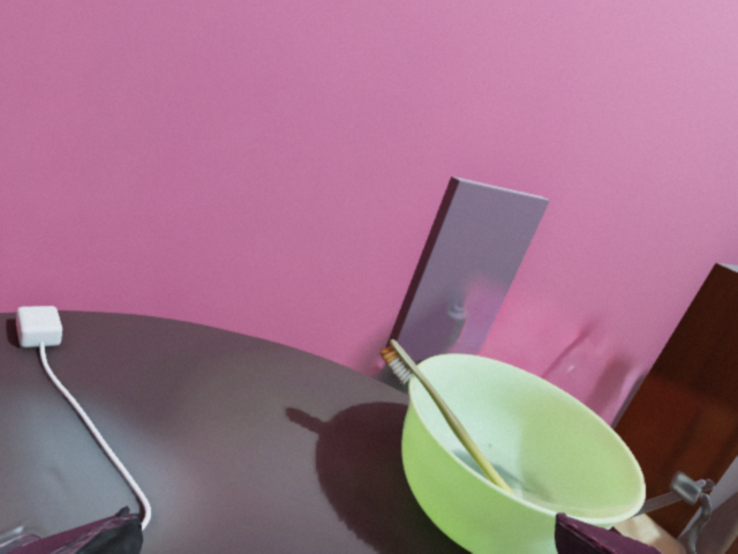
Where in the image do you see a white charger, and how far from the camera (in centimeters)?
(29, 326), 41.9 centimeters

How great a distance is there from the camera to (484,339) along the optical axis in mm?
976

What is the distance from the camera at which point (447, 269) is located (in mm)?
808

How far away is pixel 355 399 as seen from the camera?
0.508 meters

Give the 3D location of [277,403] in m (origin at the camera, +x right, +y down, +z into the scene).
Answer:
(-0.084, 0.116, 0.463)

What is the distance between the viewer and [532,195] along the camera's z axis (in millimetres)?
854

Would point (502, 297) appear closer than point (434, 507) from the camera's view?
No

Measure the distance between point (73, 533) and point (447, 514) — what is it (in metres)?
0.304

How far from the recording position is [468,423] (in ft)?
1.601

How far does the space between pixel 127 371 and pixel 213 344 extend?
94mm

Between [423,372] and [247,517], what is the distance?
0.178 m

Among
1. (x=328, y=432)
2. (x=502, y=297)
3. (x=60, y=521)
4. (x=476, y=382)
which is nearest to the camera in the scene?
(x=60, y=521)

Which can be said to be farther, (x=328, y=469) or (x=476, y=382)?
(x=476, y=382)

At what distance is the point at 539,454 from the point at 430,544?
0.499 feet

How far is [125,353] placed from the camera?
45.8 cm

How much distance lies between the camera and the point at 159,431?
0.388 meters

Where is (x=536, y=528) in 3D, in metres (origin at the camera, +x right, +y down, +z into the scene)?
(0.106, 0.158, 0.318)

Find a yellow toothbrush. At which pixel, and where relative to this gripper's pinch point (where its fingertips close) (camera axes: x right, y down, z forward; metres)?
(393, 357), offset (0.024, 0.014, 0.299)

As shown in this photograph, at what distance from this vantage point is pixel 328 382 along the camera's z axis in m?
0.520
